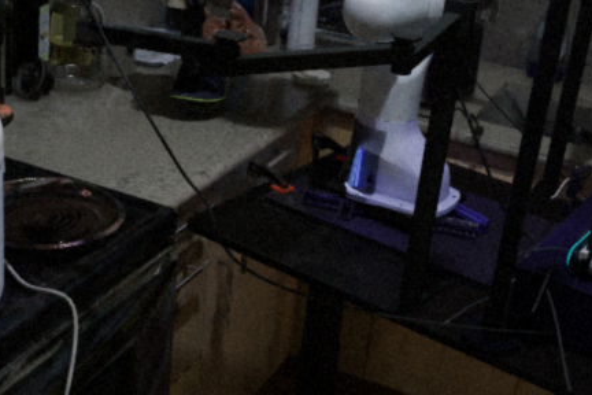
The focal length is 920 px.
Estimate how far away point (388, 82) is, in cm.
156.4
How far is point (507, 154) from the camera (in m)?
2.063
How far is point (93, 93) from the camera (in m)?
2.017
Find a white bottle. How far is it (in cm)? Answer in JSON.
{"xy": [306, 15], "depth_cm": 238.8}
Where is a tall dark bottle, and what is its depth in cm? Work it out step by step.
Position in the image: (30, 24)
Edge pixels: (15, 26), (48, 26)
Span in the image = 48 − 15 = 33 px
Physical span ≈ 6.9 cm
Depth = focal length × physical span / span in the image = 920 × 6.9 / 33 = 192.4 cm
